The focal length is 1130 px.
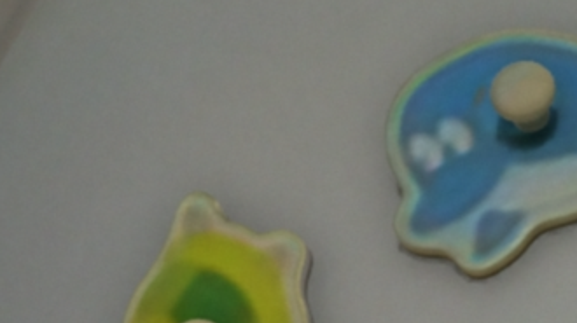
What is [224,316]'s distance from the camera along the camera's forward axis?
219 millimetres

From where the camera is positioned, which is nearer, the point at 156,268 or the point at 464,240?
the point at 464,240

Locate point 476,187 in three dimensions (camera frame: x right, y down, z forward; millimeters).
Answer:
(35, 5, 212)

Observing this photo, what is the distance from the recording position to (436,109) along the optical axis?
22.6 cm

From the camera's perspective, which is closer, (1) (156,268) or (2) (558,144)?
(2) (558,144)

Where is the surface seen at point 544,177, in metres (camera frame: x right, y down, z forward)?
(0.048, 0.003, 0.208)

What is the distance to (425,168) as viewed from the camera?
0.219 meters

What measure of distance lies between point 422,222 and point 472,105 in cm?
2.7

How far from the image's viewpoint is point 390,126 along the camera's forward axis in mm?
228

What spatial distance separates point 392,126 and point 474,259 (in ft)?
0.120

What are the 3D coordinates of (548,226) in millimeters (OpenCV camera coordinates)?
(47, 12, 204)

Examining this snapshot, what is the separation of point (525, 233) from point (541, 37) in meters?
0.045

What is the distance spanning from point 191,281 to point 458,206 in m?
0.055

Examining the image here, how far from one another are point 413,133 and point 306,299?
1.55 inches

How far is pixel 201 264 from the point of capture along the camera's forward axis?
8.95 inches

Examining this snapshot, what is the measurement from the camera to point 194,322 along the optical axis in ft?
0.679

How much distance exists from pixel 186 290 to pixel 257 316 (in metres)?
0.018

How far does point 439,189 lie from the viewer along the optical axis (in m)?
0.215

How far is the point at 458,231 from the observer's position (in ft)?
0.685

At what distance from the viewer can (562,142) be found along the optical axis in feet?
0.690
